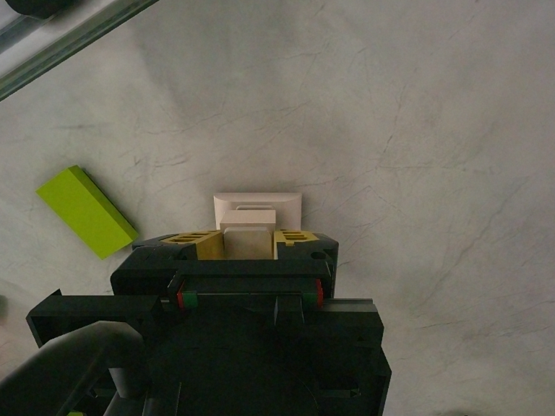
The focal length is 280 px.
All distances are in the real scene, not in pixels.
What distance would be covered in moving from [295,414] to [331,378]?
31 mm

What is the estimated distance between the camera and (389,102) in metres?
0.181

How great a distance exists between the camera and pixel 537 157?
0.194m

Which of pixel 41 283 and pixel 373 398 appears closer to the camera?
pixel 373 398

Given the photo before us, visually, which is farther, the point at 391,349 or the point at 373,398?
the point at 391,349

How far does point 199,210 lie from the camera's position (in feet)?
0.687

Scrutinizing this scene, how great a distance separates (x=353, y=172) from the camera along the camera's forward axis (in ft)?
0.650

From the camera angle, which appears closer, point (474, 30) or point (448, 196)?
point (474, 30)

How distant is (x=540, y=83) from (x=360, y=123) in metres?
0.114

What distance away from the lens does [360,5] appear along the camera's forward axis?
162 mm

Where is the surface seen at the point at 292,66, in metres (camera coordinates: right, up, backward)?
(0.009, 0.088, -0.173)

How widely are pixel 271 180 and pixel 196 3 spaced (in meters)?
0.114

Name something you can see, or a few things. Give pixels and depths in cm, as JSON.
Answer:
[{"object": "green toy brick", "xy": [91, 227], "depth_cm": 19.9}]

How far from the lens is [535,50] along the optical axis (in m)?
0.169

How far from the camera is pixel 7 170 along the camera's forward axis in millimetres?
199

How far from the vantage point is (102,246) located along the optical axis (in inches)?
8.07

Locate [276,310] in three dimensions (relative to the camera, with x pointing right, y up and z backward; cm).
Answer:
(0.0, -2.8, -7.6)

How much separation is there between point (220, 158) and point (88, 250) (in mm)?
133
